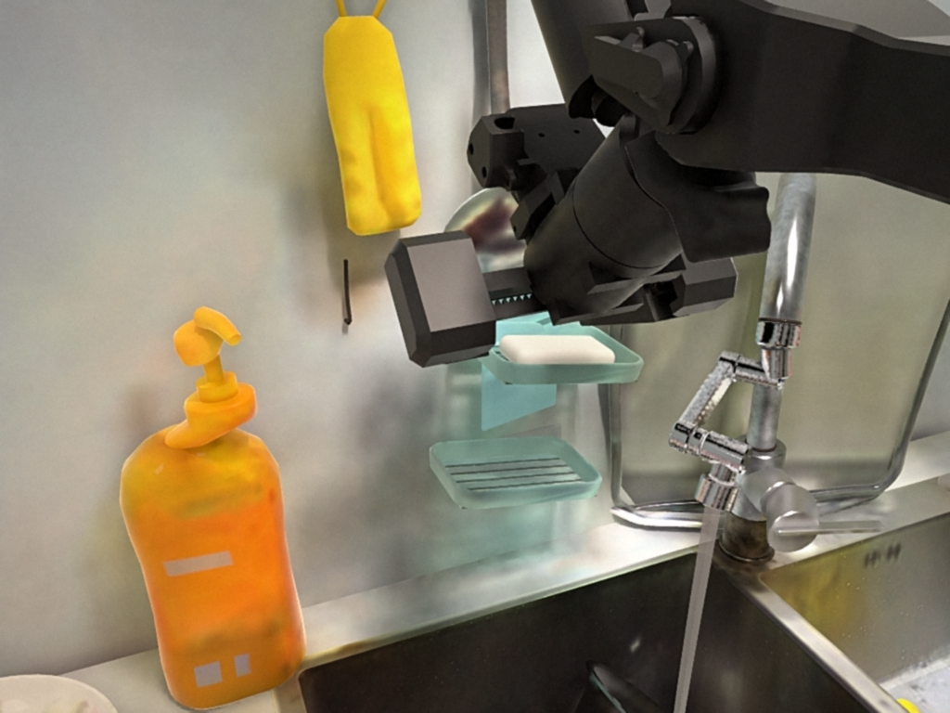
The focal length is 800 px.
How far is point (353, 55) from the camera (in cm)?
49.2
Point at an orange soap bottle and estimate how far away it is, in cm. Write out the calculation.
Location: (228, 534)
Endpoints: (127, 528), (281, 488)
Span in pixels = sqrt((281 - 127)^2 + (528 - 488)^2) = 159 px
True span: about 10.3 cm
Distance from the camera = focal length * true span / span in pixels = 800 * 10.3 / 159 = 51.8 cm
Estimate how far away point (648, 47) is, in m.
0.255
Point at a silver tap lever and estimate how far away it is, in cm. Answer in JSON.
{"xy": [783, 525], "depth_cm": 62.5}
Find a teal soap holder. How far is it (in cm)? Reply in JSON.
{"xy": [519, 446], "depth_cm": 69.4}
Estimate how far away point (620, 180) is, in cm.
30.9
